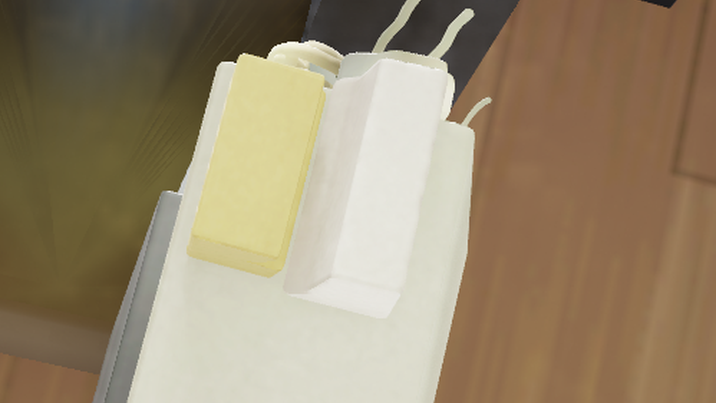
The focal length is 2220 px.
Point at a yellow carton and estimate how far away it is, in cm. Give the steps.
Location: (280, 95)
Edge pixels: (232, 268), (285, 64)
Size in pixels = √((285 − 232)² + (268 − 64)²) = 211 px
Real size ≈ 10.6 cm
Distance = focal length × real size / size in pixels = 2220 × 10.6 / 211 = 111.5 cm
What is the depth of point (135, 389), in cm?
110.6
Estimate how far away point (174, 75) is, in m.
1.906
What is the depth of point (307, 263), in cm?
112.5
